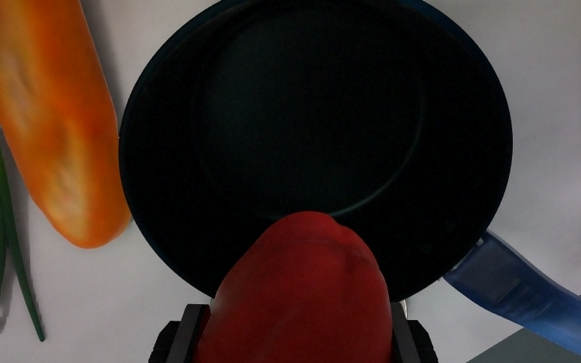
How far away does the spot at pixel x=223, y=263 sit from the point where this was shot? Answer in a sentence.

The spot at pixel x=223, y=263 lies at roughly 221 millimeters from the camera.

Camera-to-spot at pixel x=336, y=13 range? Answer in a sentence.

The spot at pixel x=336, y=13 lies at roughly 205 millimeters from the camera.

Need the farther of the spot at pixel x=352, y=258 and the spot at pixel x=524, y=173 from the camera. Answer in a sentence.

Between the spot at pixel x=352, y=258 and the spot at pixel x=524, y=173, the more distant from the lens is the spot at pixel x=524, y=173.

How far is the spot at pixel x=268, y=299 from me, looking through this camera? Answer in a sentence.

Relative to the camera, the spot at pixel x=268, y=299 sits at a depth of 97 millimeters.

Looking at this photo, is the spot at pixel x=215, y=85 farther from the camera than the spot at pixel x=250, y=339? Yes or no?

Yes

